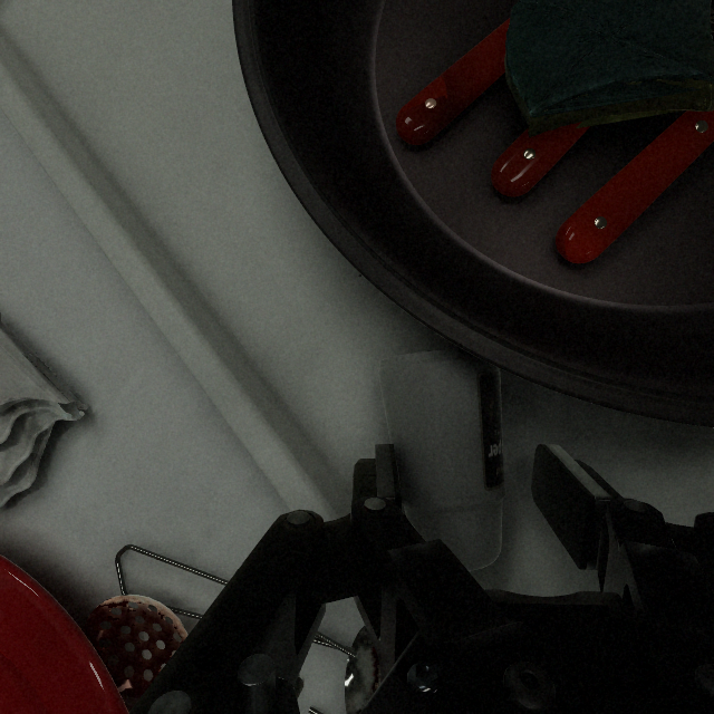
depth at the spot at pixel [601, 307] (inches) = 7.0
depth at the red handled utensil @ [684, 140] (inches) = 6.7
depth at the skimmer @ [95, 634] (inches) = 7.4
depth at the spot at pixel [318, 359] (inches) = 7.7
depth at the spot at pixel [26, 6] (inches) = 9.6
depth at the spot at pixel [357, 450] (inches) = 7.4
